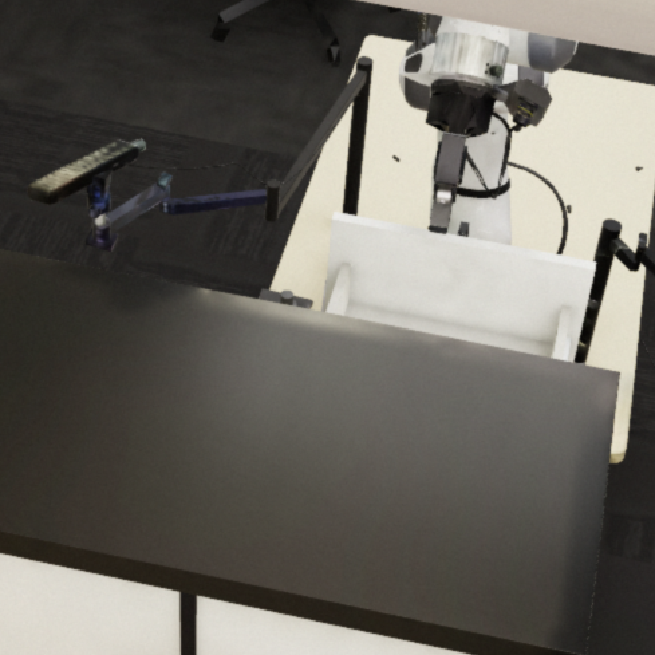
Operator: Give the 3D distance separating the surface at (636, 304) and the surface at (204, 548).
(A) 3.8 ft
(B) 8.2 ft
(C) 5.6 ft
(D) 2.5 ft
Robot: C
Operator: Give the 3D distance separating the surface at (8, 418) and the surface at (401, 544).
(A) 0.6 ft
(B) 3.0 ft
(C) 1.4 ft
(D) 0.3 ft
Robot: C
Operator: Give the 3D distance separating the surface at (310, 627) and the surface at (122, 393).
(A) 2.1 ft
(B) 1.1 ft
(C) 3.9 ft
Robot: B
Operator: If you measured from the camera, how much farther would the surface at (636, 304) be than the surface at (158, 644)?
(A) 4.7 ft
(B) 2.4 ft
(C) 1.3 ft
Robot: A
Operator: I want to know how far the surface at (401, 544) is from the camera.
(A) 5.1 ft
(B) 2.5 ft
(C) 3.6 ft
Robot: A
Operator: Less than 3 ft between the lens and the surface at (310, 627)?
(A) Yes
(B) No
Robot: B
